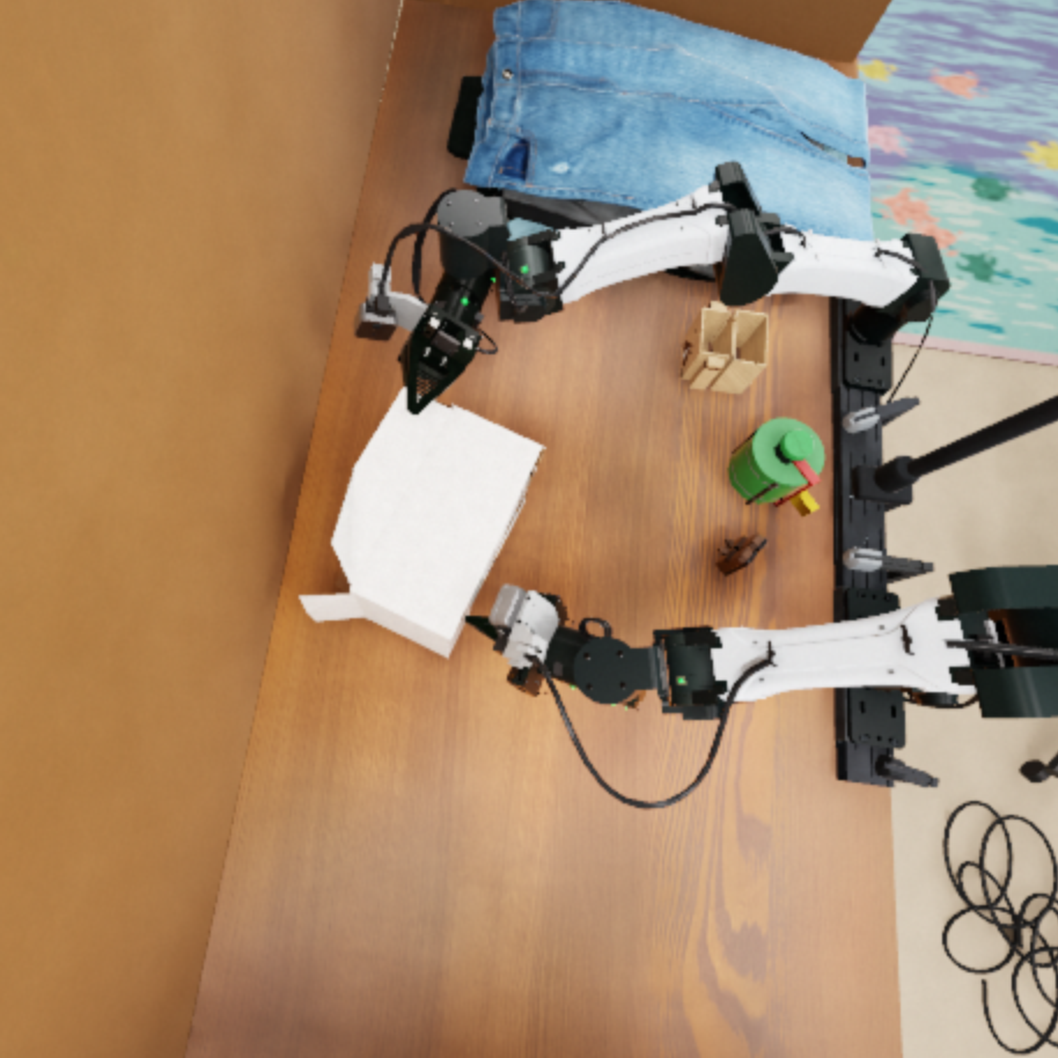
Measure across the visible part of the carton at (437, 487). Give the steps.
True size: about 26.8 cm
Opposite edges: (376, 622), (472, 413)
Apparent size = sqrt((472 - 376)^2 + (622 - 413)^2) = 230 px
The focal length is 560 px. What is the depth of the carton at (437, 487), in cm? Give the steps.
Depth = focal length * true size / apparent size = 560 * 26.8 / 230 = 65.3 cm
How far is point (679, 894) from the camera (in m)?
0.67
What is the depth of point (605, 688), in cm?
47.1
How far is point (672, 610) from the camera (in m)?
0.75
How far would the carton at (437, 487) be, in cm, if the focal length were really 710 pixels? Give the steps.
Depth = focal length * true size / apparent size = 710 * 26.8 / 230 = 82.7 cm
